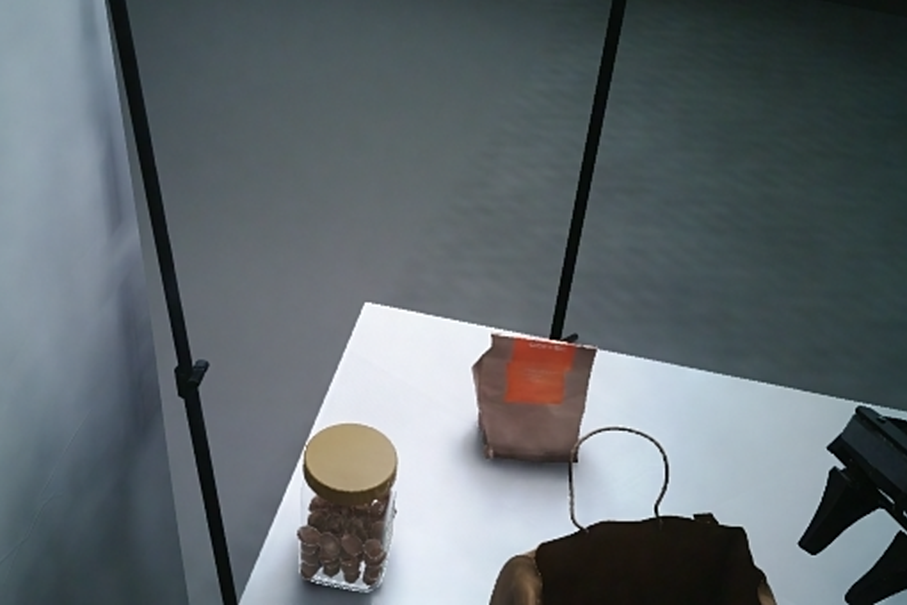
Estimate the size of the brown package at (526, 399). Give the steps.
Actual size ≈ 12.3 cm
Edge pixels: (476, 393), (585, 408)
Size in the image = √((585 - 476)² + (408 - 393)²) = 110 px
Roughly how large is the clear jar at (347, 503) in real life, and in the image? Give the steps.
Actual size ≈ 17.5 cm
Edge pixels: (341, 587), (354, 423)
Size in the image = √((354 - 341)² + (587 - 423)²) = 165 px
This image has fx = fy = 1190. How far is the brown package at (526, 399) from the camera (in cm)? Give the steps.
Distance from the camera = focal length · actual size / size in the image = 1190 · 12.3 / 110 = 133.1 cm
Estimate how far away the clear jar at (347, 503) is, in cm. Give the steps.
Distance from the camera = focal length · actual size / size in the image = 1190 · 17.5 / 165 = 126.2 cm
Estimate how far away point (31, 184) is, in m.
1.20
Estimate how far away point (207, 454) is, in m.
1.60
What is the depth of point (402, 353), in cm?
153.0
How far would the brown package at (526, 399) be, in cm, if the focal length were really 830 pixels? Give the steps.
Distance from the camera = focal length · actual size / size in the image = 830 · 12.3 / 110 = 92.8 cm
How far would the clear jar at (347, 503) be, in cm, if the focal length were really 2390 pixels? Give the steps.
Distance from the camera = focal length · actual size / size in the image = 2390 · 17.5 / 165 = 253.5 cm
